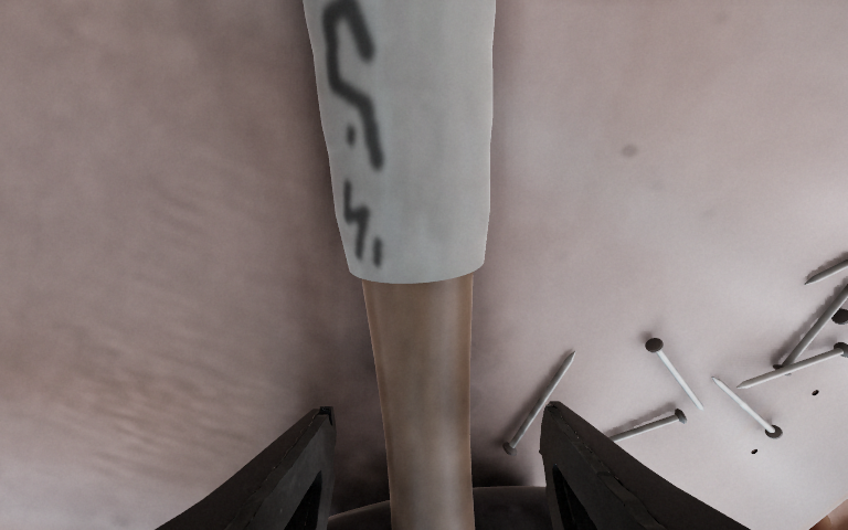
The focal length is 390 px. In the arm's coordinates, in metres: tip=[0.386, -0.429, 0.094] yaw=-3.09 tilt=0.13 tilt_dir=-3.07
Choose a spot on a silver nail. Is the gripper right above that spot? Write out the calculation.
Silver nail: pixel (797, 366)
Spot straight below the gripper: (429, 385)
Gap right in the image ≈ 0.111 m
Gap up in the image ≈ -0.003 m
Image right, in the arm's axes = (cos(yaw), sin(yaw)) = (cos(-3.09), sin(-3.09)) = (-0.999, -0.052)
Image up, in the arm's axes = (-sin(yaw), cos(yaw)) = (0.052, -0.999)
Move = gap right · image right + gap up · image up = 0.111 · (-0.999, -0.052) + (-0.003) · (0.052, -0.999) = (-0.111, -0.003) m
Target = tip + move = (0.386, -0.429) + (-0.111, -0.003) = (0.275, -0.432) m
Length of the move = √((-0.111)² + (-0.003)²) = 0.111 m
Lined up (within 0.02 m)? 0.111 ≥ 0.02, so no
